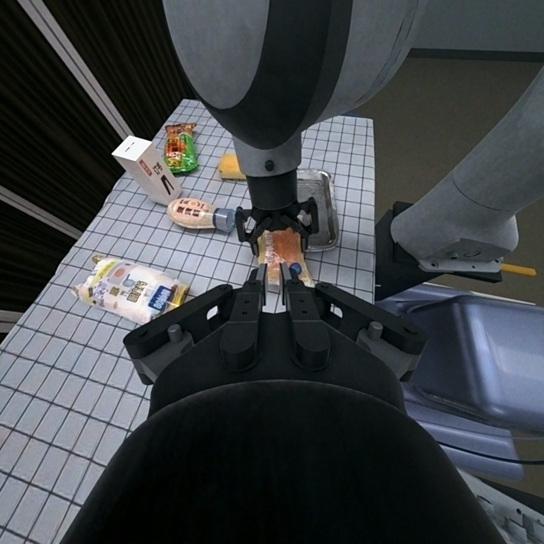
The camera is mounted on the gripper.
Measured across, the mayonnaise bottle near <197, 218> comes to 71 millimeters.
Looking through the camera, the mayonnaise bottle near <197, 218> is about 396 millimeters away.
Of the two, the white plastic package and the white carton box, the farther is the white carton box.
